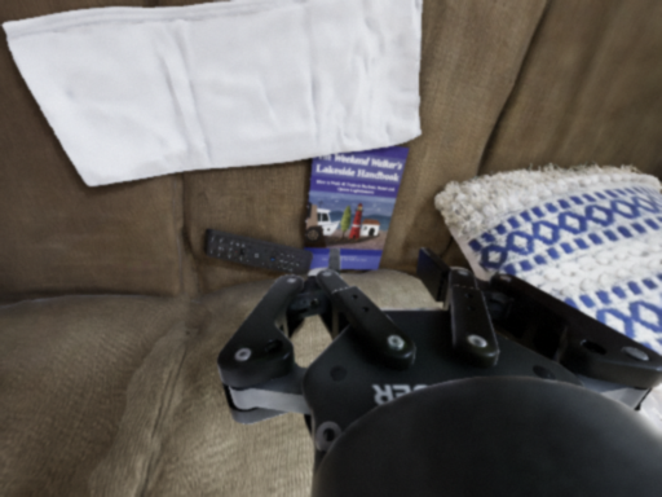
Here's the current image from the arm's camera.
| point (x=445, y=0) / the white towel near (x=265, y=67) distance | 25.5 centimetres |
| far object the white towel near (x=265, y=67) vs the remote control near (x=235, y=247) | the remote control |
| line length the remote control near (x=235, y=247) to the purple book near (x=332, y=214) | 17.1 centimetres |
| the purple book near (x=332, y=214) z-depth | 39.0 centimetres |
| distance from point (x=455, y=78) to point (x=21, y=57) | 53.3 centimetres |
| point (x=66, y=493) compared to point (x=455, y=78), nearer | point (x=66, y=493) |
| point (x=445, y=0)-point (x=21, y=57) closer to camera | point (x=21, y=57) |
